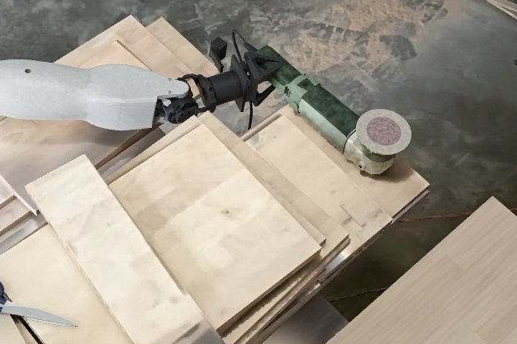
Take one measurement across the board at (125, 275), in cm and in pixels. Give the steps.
Physical size ~ 10.5 cm
Edge pixels: (98, 295), (158, 253)
Size in the image = sqrt((158 - 98)**2 + (295 - 253)**2) = 73 px
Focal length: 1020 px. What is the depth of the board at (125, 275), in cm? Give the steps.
Depth = focal length * physical size / size in the image = 1020 * 10.5 / 73 = 146.7 cm
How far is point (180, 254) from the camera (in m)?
1.549
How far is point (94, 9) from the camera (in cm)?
322.8
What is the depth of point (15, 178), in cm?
186.3
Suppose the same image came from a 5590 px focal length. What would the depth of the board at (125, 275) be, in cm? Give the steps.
Depth = focal length * physical size / size in the image = 5590 * 10.5 / 73 = 804.0 cm
